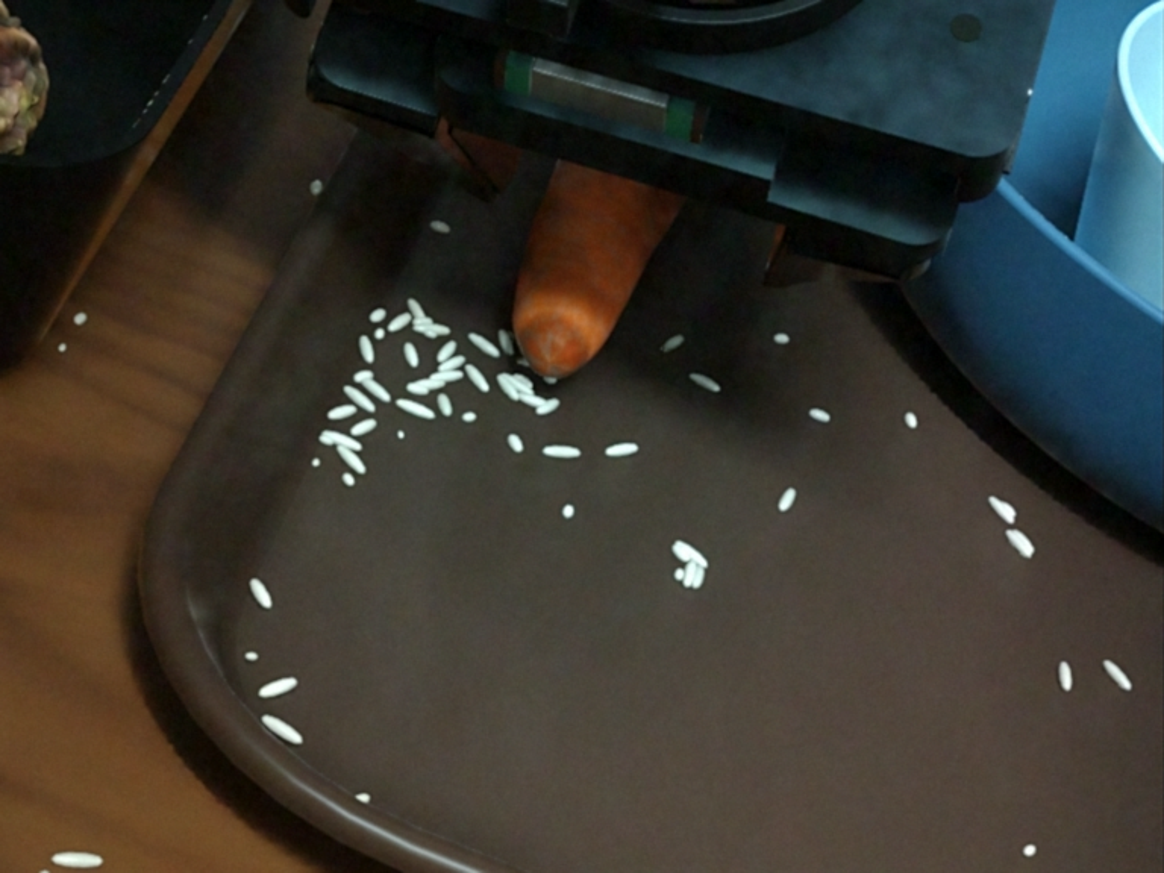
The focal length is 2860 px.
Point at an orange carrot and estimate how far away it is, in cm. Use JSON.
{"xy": [576, 222], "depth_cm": 46.3}
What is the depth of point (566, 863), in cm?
37.8
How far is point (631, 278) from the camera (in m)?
0.464
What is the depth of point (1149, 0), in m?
0.593
